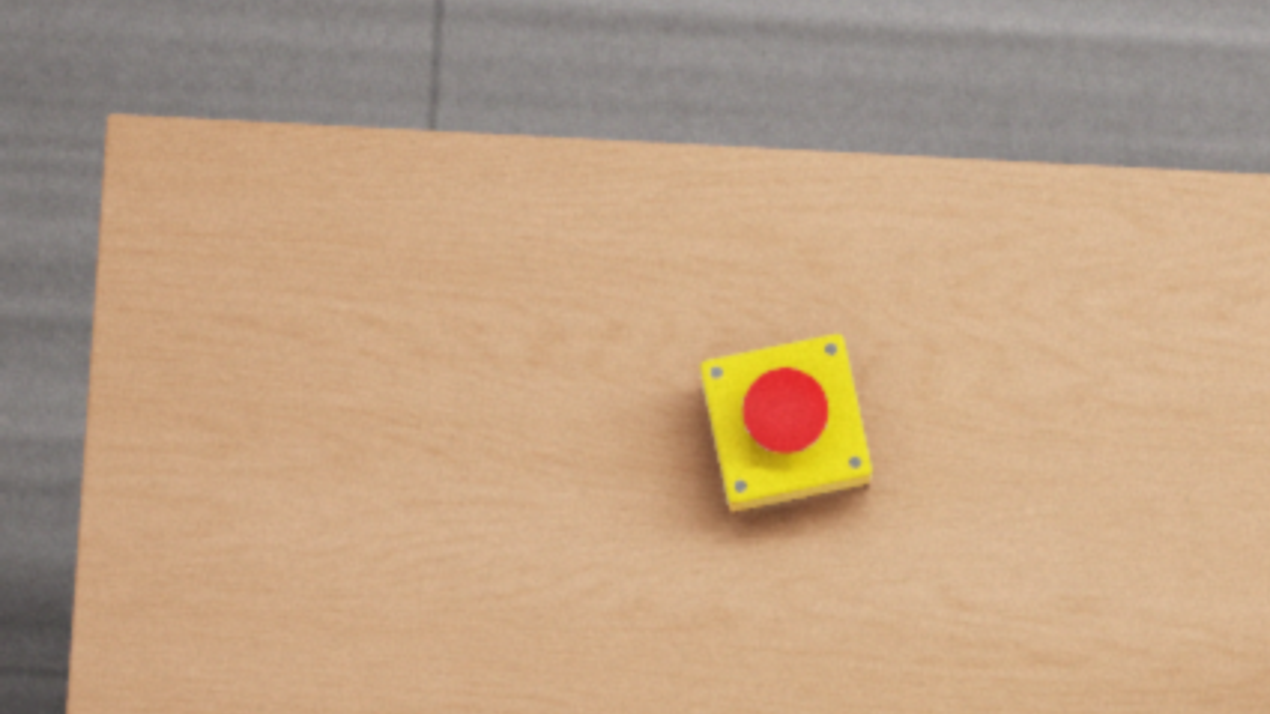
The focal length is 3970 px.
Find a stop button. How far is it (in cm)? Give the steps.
Location: (763, 455)
Endpoints: (770, 347), (803, 504)
Size in pixels = √((803 − 770)² + (504 − 347)²) = 160 px
Actual size ≈ 7.7 cm
Depth = focal length × actual size ÷ size in pixels = 3970 × 7.7 ÷ 160 = 191.1 cm
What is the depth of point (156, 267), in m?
1.882
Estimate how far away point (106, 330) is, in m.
1.878
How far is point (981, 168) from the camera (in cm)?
190.1
